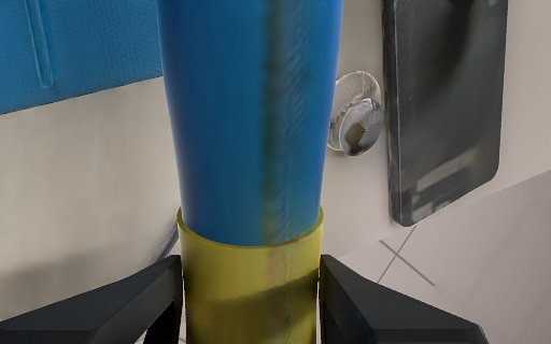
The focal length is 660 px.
The camera sees point (282,90) at a depth of 13.3 centimetres.
Comparing the dark grey phone at (446,49) with point (184,217), the object at greater depth is the dark grey phone at (446,49).
Of point (231,129) and point (429,41), the one with the larger depth is point (429,41).
Straight-line distance, point (282,237) to point (143,314): 3.5 centimetres.
Point (143,314) lies at roughly 13.7 centimetres from the camera.
Along the camera's viewing axis, point (137,54) is 21.8 centimetres out.
Point (282,237) lies at roughly 15.0 centimetres from the camera.
